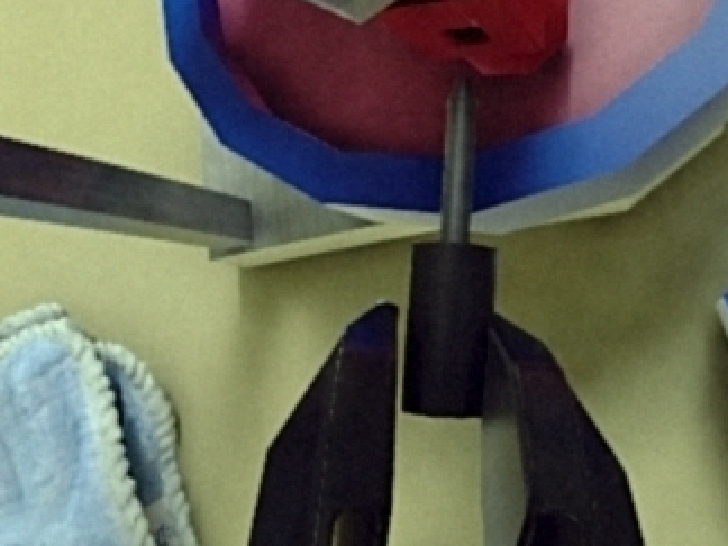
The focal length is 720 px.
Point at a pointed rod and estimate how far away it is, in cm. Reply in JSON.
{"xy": [446, 338], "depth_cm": 11.2}
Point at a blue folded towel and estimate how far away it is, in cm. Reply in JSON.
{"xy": [57, 486], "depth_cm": 24.2}
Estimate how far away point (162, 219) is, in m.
0.184
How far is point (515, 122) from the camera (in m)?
0.144
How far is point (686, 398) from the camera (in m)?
0.196
